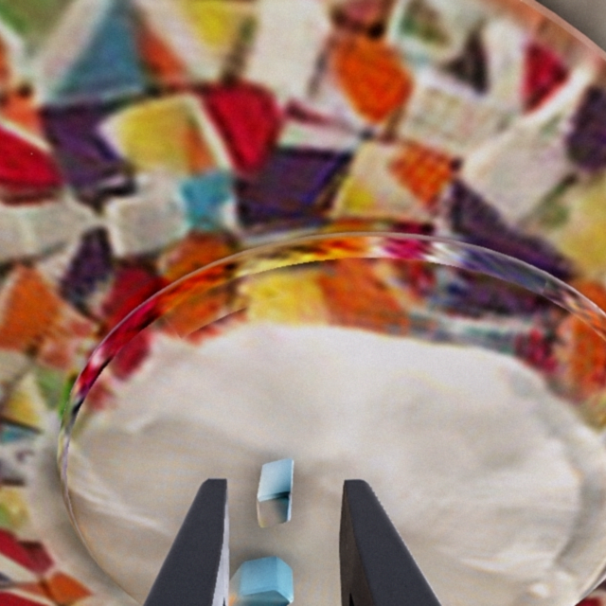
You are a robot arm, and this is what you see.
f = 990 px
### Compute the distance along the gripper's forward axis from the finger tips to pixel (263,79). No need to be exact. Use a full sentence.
Along the gripper's pointing direction, pixel (263,79) lies ahead of the fingertips by 2 centimetres.

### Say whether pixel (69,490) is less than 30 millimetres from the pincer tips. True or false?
False

